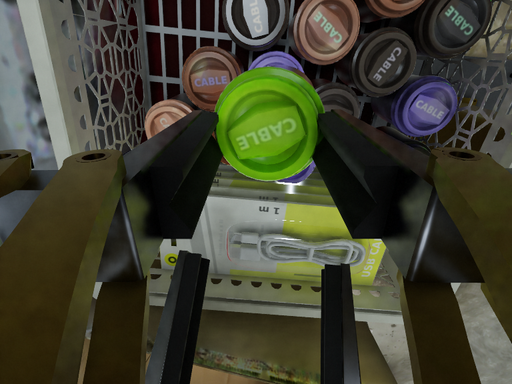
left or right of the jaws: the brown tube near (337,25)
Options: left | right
right
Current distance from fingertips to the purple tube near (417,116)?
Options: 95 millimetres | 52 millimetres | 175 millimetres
175 millimetres
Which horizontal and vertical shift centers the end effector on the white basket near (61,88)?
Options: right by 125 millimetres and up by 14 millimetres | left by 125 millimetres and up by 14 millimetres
left by 125 millimetres and up by 14 millimetres
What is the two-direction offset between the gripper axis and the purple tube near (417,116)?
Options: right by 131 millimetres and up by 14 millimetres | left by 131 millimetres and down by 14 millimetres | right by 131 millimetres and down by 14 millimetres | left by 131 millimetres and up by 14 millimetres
right by 131 millimetres and down by 14 millimetres
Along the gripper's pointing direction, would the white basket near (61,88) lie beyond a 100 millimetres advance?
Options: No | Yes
No
